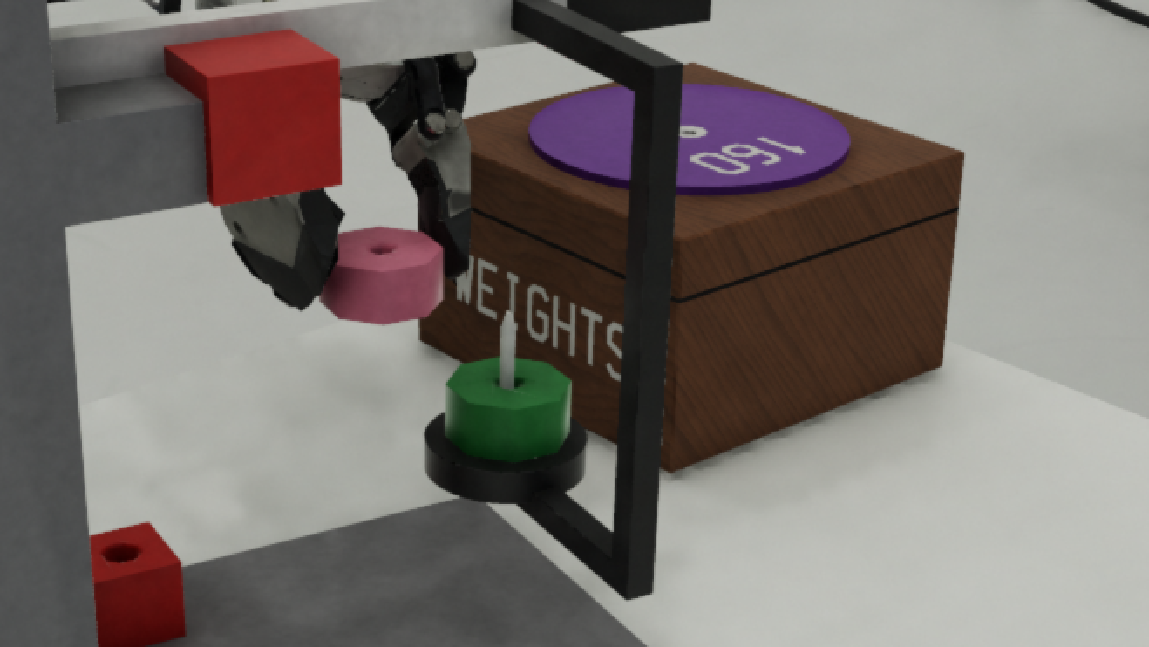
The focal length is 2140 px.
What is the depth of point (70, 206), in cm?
58.6
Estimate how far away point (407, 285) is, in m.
0.73
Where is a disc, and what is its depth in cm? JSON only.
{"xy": [740, 131], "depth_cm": 93.8}
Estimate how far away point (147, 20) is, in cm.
61.8
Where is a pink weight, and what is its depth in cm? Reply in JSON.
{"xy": [377, 286], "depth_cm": 72.6}
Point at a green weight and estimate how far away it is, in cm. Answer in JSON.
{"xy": [483, 415], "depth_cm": 71.3}
